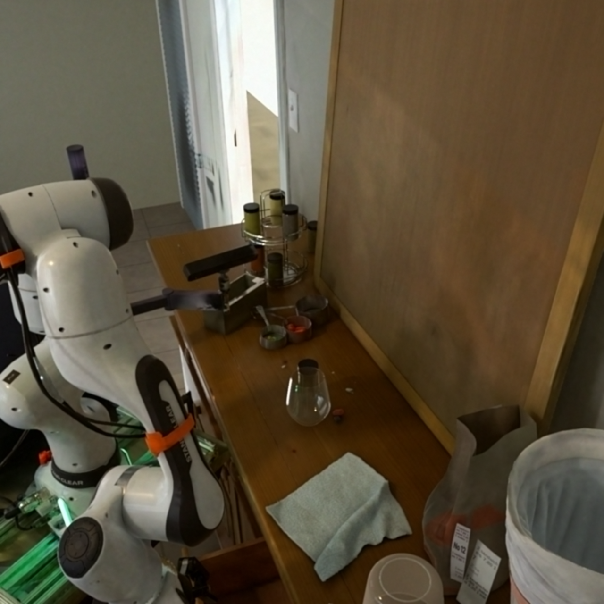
From where this photo was taken, how far away is the metal measuring cups at <312, 311>?
(1) 3.6 ft (2) 5.9 ft (3) 2.2 ft (4) 9.8 ft
Answer:
(2) 5.9 ft
Depth reading at the light blue towel at <367, 509>?
(1) 2.0 ft (2) 2.8 ft (3) 1.4 ft (4) 4.1 ft
Answer:
(4) 4.1 ft
Compared with the clear stemless glass at <310, 380>, is the wire spice rack at <289, 275> closer to the camera?
(1) No (2) Yes
Answer:
(1) No
Has the spot at pixel <375, 3> got more than 9 ft of space between it and the camera?
(1) No (2) Yes
Answer:
(1) No
i need the depth for the spot at pixel <79, 458>
(1) 2.0 ft (2) 4.0 ft
Answer:
(2) 4.0 ft
What's the range from the camera to the spot at pixel <329, 343>?
(1) 3.4 ft (2) 5.6 ft
Answer:
(2) 5.6 ft
How far does the camera sit from the spot at pixel <434, 564>?
(1) 3.7 ft (2) 2.1 ft (3) 1.2 ft (4) 6.6 ft
Answer:
(1) 3.7 ft
Is the spot at pixel <254, 496> located more distant from the camera compared to the spot at pixel <367, 310>?
(1) No (2) Yes
Answer:
(1) No
